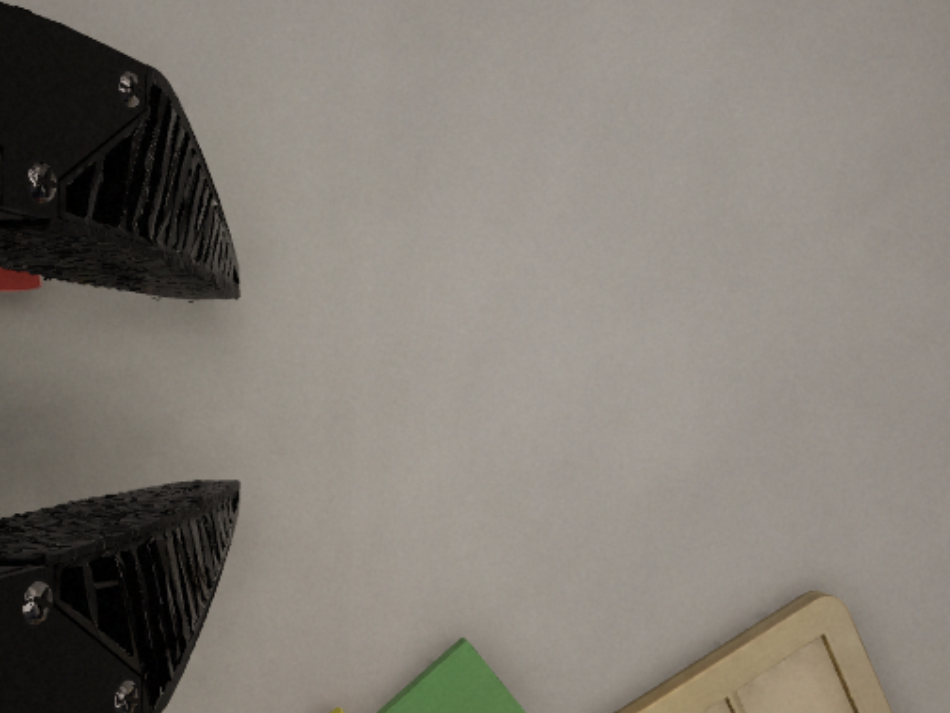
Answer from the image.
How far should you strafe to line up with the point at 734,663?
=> Roughly 4 inches right for the point at 734,663.
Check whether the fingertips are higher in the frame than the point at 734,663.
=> Yes.
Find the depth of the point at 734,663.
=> 10 inches from the camera.
